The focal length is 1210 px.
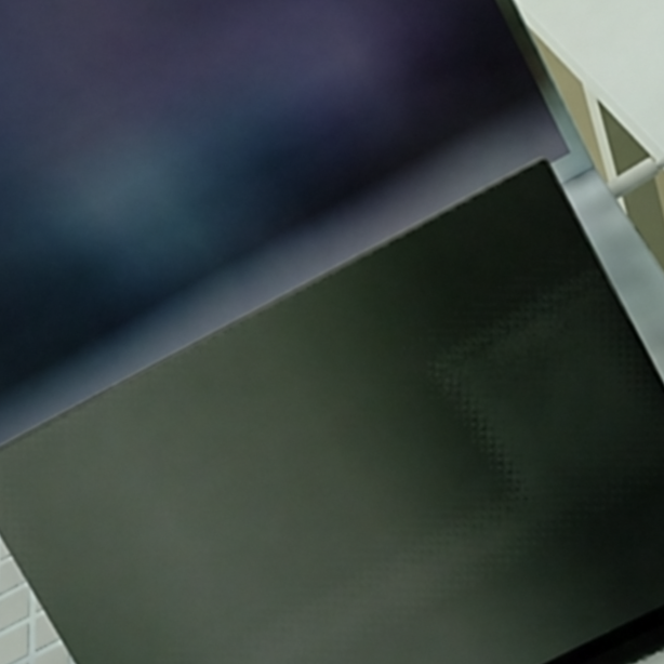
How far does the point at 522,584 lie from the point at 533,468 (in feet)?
0.114

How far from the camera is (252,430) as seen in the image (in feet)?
1.155

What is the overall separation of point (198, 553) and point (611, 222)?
220 mm

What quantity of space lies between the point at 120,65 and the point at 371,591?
235mm

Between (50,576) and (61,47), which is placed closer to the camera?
(50,576)

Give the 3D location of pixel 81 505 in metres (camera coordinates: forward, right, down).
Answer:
(0.362, -0.073, 0.051)

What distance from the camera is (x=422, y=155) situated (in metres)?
0.496

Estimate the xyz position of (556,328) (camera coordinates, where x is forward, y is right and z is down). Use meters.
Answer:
(0.337, 0.063, -0.001)

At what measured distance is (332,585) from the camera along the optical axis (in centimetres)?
35.7

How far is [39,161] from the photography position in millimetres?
491

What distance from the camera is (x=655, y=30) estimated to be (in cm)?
73.9

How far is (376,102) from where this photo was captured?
1.594ft

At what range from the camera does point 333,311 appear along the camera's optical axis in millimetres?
343

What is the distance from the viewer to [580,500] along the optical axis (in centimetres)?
34.4

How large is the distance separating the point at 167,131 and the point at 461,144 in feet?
0.391

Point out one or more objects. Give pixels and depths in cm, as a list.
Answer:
- tablet (337, 447): 35.0 cm
